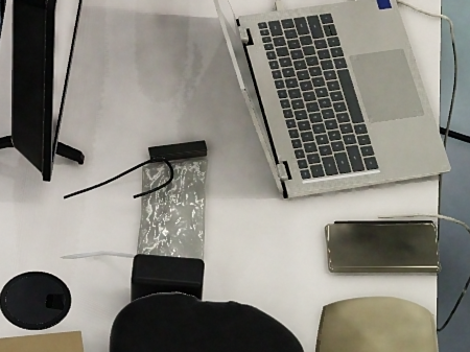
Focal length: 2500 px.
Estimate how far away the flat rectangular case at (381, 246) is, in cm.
324.3
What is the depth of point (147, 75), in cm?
340.4
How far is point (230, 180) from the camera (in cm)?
329.5
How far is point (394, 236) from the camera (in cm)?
323.1
